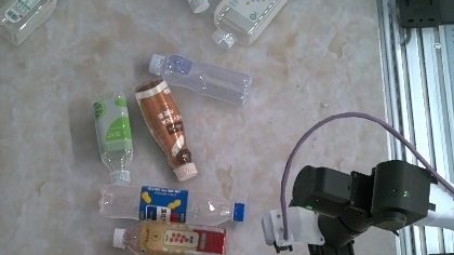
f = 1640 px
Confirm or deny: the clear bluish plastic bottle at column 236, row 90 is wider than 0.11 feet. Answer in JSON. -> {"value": true}
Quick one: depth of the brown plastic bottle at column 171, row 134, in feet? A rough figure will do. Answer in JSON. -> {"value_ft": 9}
